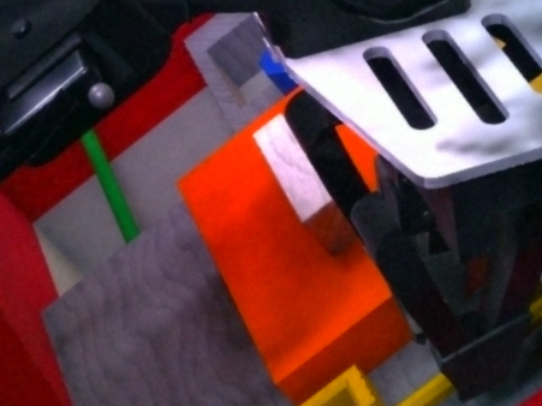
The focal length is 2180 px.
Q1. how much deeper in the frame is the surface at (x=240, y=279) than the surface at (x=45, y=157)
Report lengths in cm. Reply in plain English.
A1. That's about 16.7 centimeters.

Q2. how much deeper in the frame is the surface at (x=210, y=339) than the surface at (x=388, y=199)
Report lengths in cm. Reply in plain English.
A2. That's about 15.9 centimeters.

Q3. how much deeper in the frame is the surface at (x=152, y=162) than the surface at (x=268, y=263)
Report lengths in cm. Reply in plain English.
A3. That's about 17.7 centimeters.

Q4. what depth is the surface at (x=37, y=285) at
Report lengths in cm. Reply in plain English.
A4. 78.5 centimeters or so.

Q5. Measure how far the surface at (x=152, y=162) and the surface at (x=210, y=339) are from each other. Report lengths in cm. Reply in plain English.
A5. My estimate is 16.7 centimeters.

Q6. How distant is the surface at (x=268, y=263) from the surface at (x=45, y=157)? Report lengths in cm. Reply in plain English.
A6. Roughly 17.4 centimeters.

